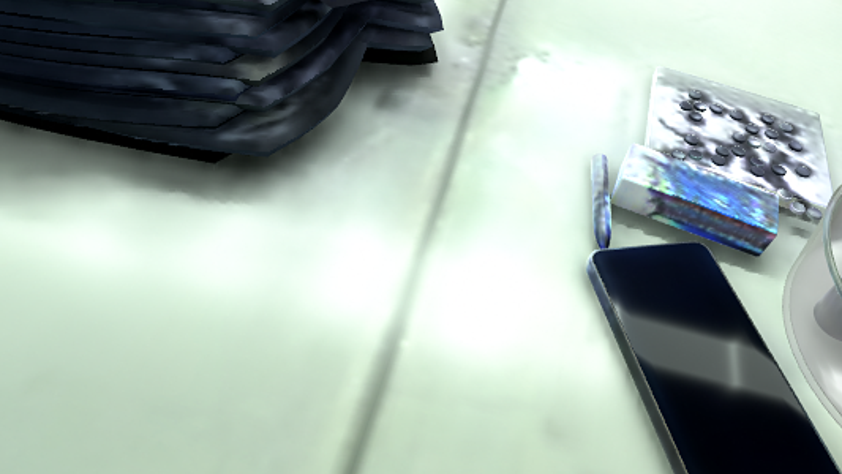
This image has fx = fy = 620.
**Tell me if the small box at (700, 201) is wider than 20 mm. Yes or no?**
yes

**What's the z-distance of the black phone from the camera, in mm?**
approximately 278 mm

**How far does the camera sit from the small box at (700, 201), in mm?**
approximately 356 mm

